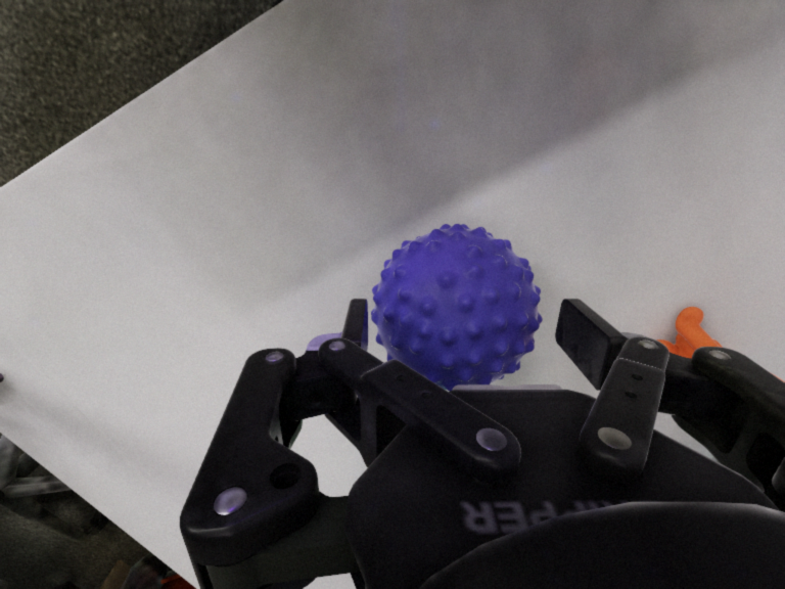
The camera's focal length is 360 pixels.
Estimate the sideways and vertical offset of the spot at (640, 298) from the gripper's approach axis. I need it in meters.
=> Move 0.13 m right and 0.02 m down.
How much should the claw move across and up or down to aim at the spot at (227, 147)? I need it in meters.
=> Correction is 0.12 m left and 0.07 m up.
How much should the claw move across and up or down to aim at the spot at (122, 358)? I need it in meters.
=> Correction is 0.21 m left and 0.07 m down.
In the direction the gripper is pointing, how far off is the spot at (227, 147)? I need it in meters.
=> The spot at (227, 147): 0.06 m.
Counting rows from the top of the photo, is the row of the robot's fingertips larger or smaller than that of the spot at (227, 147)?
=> The row number is larger for the robot's fingertips.
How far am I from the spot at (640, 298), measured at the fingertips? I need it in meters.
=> 0.14 m away.
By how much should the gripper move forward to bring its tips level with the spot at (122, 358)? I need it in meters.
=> That'd be 0.06 m.
